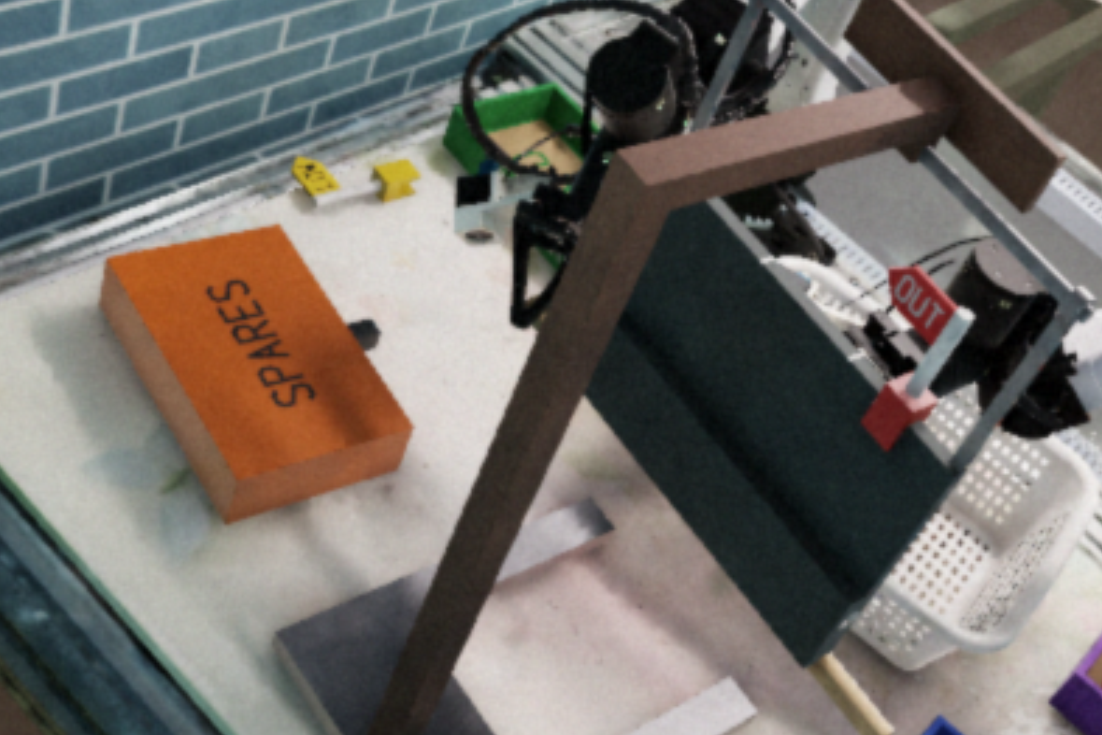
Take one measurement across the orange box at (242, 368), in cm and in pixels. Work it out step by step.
Physical size ~ 14.8 cm
Endpoints: (162, 415), (338, 314)
Size in pixels = sqrt((338 - 162)**2 + (415 - 314)**2) = 203 px
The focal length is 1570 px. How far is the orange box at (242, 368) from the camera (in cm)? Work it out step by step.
Distance = focal length * physical size / size in pixels = 1570 * 14.8 / 203 = 114.5 cm
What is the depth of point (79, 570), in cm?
106.3
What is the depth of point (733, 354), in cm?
99.1
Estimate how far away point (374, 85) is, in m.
1.51
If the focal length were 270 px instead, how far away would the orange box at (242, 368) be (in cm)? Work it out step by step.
Distance = focal length * physical size / size in pixels = 270 * 14.8 / 203 = 19.7 cm
